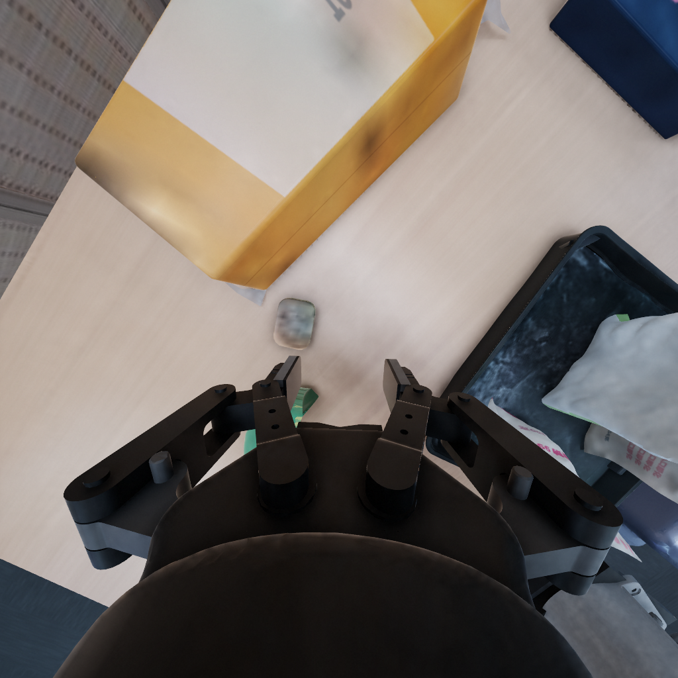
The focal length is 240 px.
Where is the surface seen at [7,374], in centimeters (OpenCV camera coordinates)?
(-36.7, 3.9, 26.5)

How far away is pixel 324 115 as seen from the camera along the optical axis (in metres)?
0.159

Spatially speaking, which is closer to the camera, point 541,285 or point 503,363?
point 541,285

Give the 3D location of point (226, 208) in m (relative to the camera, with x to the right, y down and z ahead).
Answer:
(-0.080, -0.093, 0.171)

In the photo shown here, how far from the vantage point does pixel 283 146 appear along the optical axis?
0.162 meters

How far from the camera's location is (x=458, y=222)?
24.2 centimetres

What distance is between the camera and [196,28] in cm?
14.5

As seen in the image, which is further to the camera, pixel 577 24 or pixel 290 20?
pixel 577 24

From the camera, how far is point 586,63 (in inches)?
8.33

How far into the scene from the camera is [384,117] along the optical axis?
17.2 centimetres

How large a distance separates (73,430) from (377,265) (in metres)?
0.404

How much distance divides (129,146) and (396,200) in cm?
21.0

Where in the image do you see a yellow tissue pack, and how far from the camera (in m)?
[265,108], 0.156 m

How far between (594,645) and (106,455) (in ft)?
2.279

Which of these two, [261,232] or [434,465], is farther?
[261,232]

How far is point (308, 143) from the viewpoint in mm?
162

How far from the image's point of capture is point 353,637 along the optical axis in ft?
0.064

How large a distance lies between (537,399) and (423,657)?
0.367 metres
